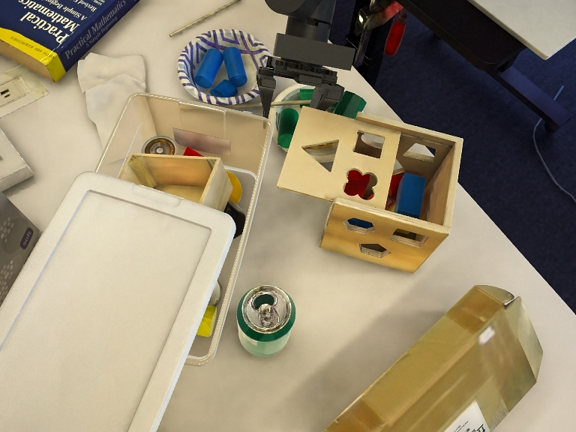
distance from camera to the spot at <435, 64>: 185.6 centimetres
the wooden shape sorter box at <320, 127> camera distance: 63.1 centimetres
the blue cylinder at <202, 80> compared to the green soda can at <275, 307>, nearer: The green soda can
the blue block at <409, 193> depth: 66.4 centimetres
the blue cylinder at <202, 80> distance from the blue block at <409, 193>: 37.0 centimetres
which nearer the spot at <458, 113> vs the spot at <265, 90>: The spot at <265, 90>
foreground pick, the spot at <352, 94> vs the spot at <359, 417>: The spot at <359, 417>
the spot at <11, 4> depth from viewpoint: 79.4 centimetres
